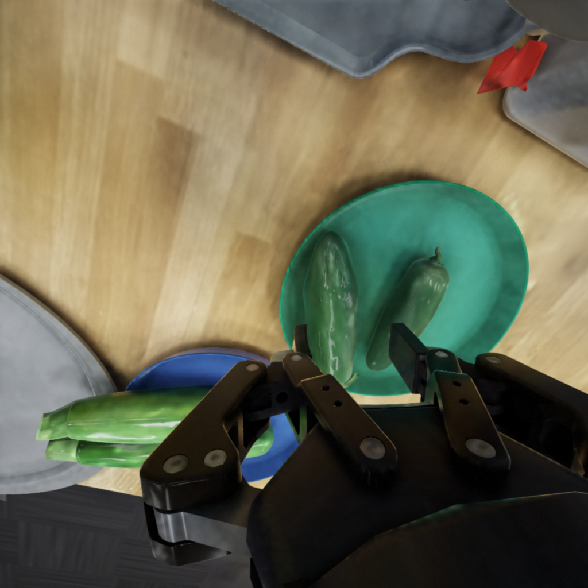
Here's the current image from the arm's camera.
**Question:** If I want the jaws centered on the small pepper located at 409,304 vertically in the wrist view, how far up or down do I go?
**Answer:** Up: 0.6 centimeters.

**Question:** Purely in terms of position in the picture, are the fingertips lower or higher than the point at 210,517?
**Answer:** Higher.

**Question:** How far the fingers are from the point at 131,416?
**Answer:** Around 18.0 centimeters.

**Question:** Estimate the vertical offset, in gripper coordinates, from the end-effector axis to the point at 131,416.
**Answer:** Down: 8.2 centimeters.

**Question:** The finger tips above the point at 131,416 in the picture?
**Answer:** Yes.

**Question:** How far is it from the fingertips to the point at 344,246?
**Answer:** Around 6.1 centimeters.

